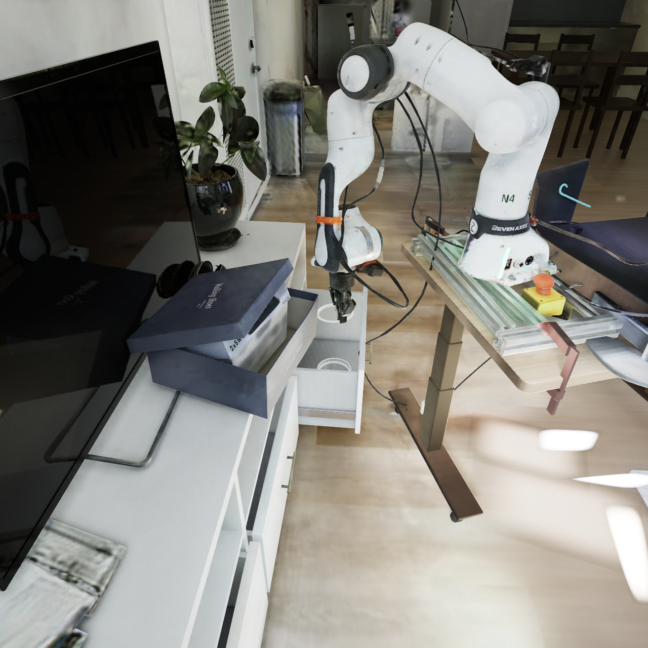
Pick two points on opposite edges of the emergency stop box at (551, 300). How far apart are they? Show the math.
Physical size ≈ 10.3 cm
Edges: (535, 286), (568, 315)
Apparent size = √((568 - 535)² + (315 - 286)²) = 44 px
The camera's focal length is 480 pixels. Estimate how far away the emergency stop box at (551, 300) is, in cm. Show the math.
Depth = focal length × physical size / apparent size = 480 × 10.3 / 44 = 112.4 cm
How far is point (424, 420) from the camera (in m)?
1.546
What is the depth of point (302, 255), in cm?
181.5
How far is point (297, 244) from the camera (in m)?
1.618
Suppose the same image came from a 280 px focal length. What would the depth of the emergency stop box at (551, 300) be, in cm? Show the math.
Depth = focal length × physical size / apparent size = 280 × 10.3 / 44 = 65.5 cm
